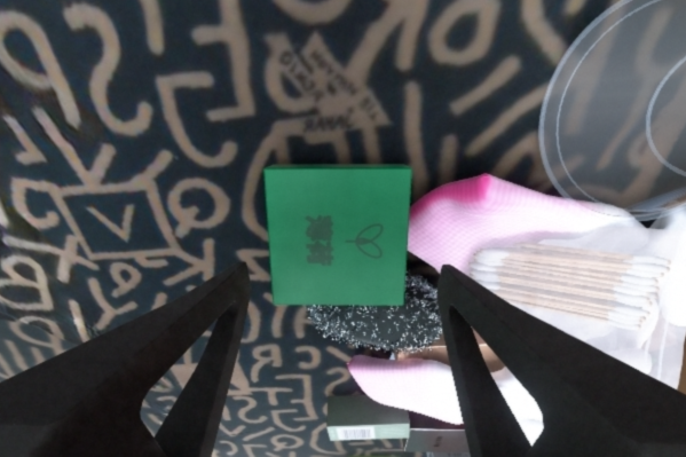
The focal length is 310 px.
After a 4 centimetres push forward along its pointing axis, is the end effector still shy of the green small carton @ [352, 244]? no
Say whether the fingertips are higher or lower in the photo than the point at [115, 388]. higher
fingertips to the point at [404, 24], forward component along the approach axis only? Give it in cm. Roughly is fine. ~4 centimetres
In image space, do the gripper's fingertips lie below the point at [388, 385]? no
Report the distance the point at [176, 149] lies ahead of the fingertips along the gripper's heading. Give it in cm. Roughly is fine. ~4 centimetres
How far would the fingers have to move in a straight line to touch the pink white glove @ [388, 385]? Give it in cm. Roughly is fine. ~10 centimetres
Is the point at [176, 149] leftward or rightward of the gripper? left
